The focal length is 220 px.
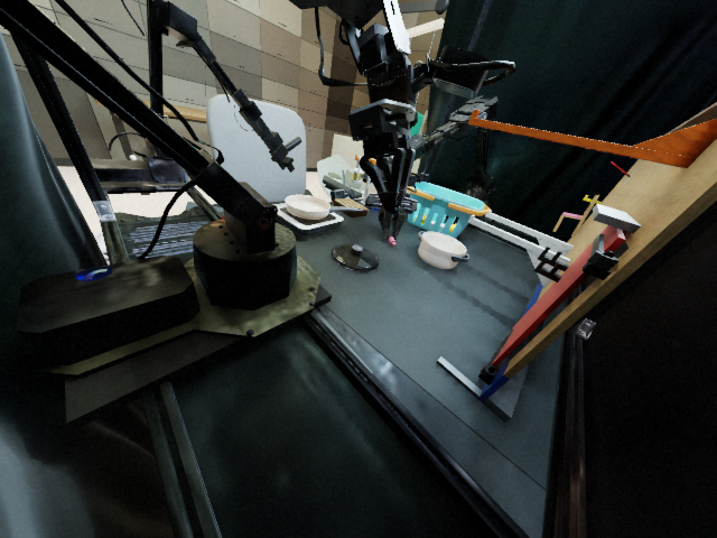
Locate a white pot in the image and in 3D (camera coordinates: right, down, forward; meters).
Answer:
[435,256], at (0.193, -0.032, 0.541)

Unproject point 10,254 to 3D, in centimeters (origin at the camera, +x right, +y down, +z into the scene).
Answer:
(-37.0, -1.5, 22.9)

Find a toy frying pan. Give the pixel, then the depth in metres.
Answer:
(297,203), 0.601 metres

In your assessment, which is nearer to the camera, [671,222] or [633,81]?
[671,222]

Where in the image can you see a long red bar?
(559,296)

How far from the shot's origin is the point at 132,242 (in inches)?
15.47

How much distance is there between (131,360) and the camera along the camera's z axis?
212mm

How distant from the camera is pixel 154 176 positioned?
1.768 ft

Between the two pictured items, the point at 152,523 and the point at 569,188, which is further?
the point at 569,188

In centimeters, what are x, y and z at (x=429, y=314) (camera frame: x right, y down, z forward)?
(13.4, 8.5, 40.5)

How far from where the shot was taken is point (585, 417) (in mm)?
289

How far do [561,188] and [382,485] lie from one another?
3.633 feet

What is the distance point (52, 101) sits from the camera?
1.025 ft

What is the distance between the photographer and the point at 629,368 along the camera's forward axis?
0.889 feet

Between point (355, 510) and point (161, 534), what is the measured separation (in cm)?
32.5

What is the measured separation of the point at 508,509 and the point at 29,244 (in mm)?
588

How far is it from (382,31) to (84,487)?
539mm

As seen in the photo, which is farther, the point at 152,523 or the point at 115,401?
the point at 152,523

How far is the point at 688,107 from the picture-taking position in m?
0.61

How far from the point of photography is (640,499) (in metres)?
0.17
